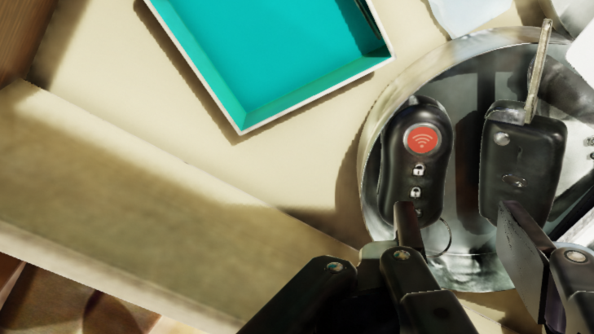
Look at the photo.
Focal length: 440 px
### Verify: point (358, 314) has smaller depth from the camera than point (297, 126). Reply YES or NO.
YES

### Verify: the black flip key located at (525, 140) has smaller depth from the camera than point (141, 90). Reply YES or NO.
YES

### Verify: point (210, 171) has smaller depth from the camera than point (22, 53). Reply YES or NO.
NO

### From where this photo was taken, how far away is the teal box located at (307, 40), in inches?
6.9 inches

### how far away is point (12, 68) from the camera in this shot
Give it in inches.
7.0 inches

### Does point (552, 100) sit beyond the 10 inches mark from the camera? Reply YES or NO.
NO

